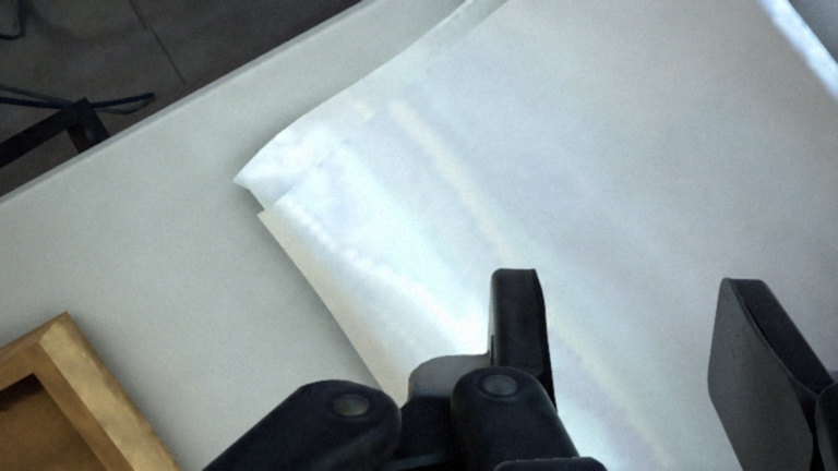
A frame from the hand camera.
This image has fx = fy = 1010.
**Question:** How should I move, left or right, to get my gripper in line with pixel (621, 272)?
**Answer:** Right.

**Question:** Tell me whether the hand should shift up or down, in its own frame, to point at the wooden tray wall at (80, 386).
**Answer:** Down.

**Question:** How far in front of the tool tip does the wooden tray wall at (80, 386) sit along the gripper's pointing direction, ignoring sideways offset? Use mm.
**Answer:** Approx. 130 millimeters.

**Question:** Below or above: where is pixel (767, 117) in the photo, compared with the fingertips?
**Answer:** Above.

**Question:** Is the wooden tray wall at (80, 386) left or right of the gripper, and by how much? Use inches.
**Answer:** 5.9 inches left.

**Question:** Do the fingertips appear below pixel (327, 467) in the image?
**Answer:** Nope.

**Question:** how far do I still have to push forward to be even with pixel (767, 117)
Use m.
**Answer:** Approx. 0.135 meters.

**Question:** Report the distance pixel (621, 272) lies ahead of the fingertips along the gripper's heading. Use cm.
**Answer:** Approx. 15.1 centimeters.

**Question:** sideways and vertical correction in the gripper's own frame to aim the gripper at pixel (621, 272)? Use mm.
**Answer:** 27 millimeters right and 53 millimeters down.

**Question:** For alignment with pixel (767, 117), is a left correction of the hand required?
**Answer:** Nope.

